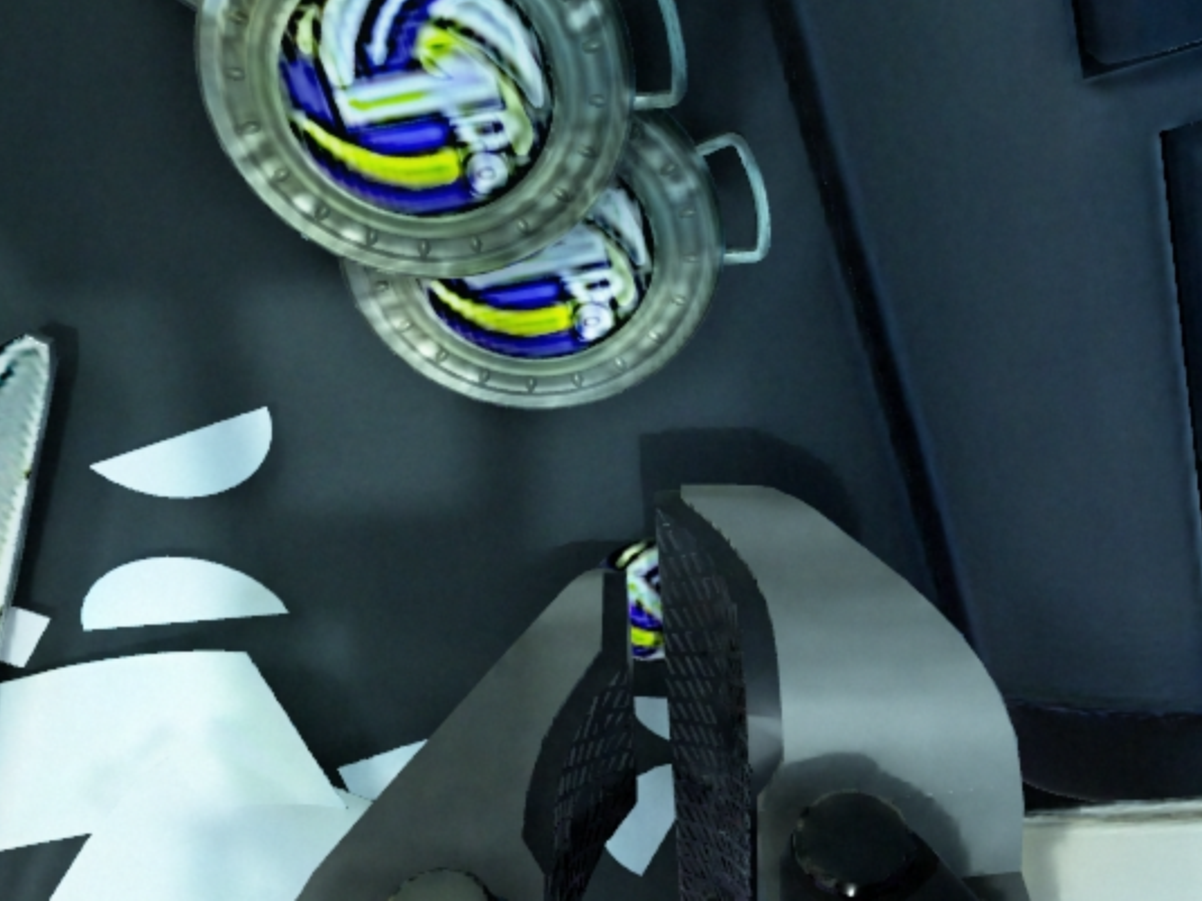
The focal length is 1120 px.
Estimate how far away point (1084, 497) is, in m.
0.114
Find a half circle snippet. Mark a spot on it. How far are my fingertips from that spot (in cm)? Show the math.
Where the fingertips would meet: pixel (647, 581), depth: about 13.0 cm
Half circle snippet: pixel (113, 605), depth: about 12.6 cm
Ahead = object depth - fingertip depth = 12.6 - 13.0 = -0.4 cm
Right of the fingertips: about -6.0 cm
Down from the fingertips: about 0.2 cm
Total distance = sqrt(ahead^2 + right^2 + down^2) = sqrt((-0.4)^2 + (-6.0)^2 + 0.2^2) = 6.0 cm
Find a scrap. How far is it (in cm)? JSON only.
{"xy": [225, 452], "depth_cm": 11.6}
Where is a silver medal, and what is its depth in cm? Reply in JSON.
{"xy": [490, 108], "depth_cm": 9.5}
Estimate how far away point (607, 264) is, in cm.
10.6
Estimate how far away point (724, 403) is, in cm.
11.8
